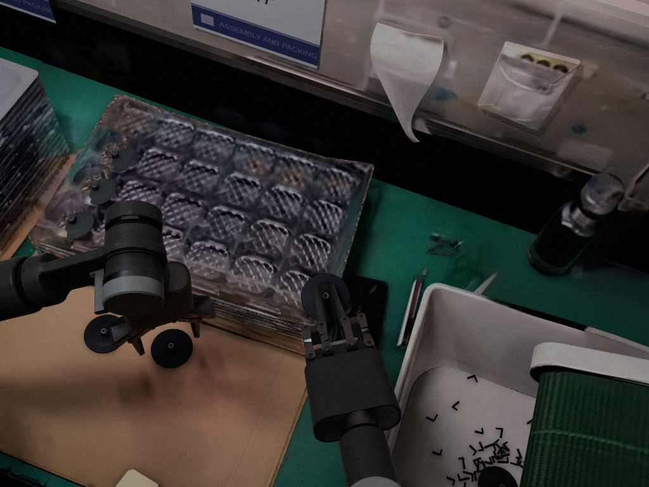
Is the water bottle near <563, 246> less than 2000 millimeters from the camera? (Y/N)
Y
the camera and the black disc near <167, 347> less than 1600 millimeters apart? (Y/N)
Y
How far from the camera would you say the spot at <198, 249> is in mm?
1006 millimeters
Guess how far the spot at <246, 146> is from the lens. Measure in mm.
1118 millimeters
